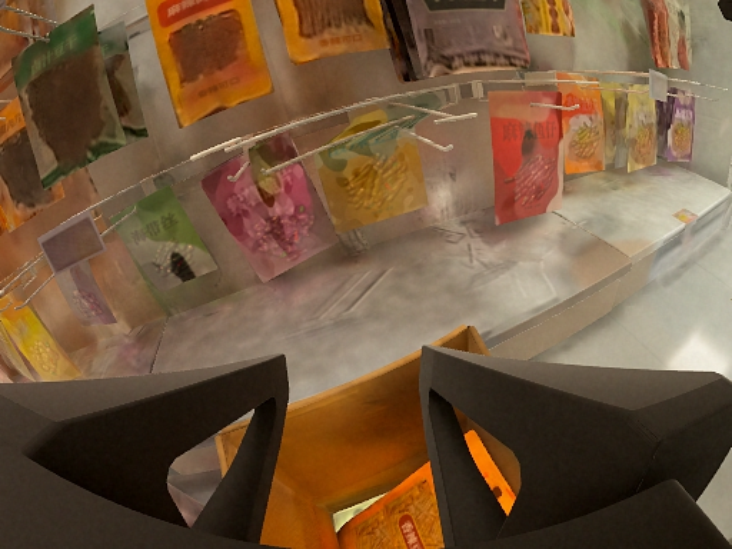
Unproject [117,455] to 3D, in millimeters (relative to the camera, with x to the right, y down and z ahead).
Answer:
(-26, 19, 24)

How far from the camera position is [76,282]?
1.446 ft

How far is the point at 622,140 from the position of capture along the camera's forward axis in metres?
0.569

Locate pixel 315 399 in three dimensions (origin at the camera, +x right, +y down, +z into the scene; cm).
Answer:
(-3.8, 9.5, 23.4)

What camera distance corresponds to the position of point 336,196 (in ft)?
1.602

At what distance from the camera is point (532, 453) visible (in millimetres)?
29

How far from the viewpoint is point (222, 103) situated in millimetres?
394

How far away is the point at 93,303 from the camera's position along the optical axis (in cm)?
46.8

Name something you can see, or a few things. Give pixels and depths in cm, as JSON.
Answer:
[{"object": "violet packet", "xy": [686, 117], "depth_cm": 52.8}, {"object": "amber packet", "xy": [223, 47], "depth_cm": 35.1}, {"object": "green packet", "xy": [165, 243], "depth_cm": 44.5}, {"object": "red packet", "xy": [536, 182], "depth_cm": 48.2}]

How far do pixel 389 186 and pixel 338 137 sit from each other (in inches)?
4.35

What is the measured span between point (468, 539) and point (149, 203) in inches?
20.83

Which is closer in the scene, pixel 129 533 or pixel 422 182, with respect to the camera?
pixel 129 533

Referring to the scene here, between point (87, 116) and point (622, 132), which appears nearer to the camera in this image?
point (87, 116)

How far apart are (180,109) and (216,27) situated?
0.426 feet

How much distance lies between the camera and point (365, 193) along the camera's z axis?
0.491 meters

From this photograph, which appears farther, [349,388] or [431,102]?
[431,102]

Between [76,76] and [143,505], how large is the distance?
0.499 metres

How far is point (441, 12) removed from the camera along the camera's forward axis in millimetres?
323
